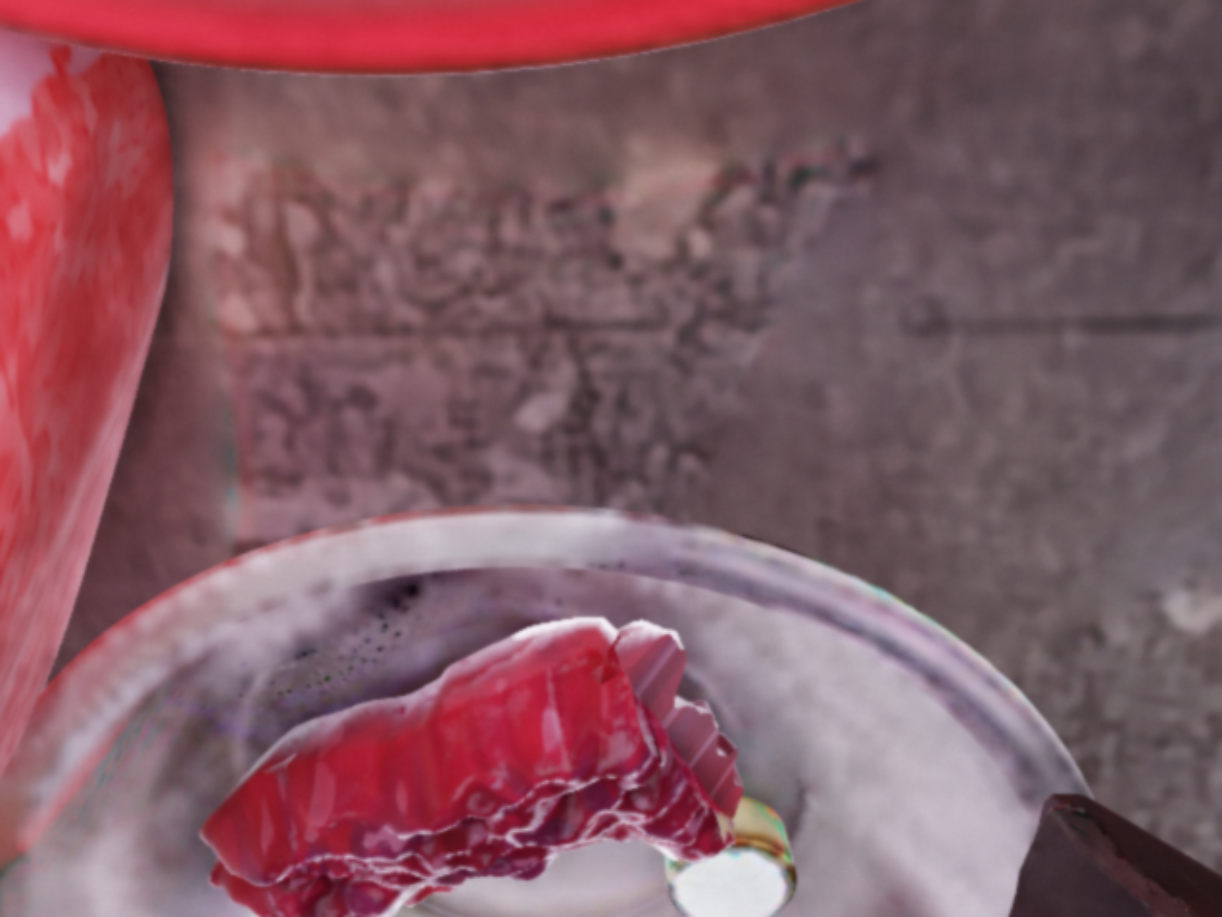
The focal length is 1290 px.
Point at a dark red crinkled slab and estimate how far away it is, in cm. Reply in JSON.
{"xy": [429, 789], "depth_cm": 38.3}
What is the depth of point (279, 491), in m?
0.411
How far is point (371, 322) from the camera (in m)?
0.380
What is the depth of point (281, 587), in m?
0.323
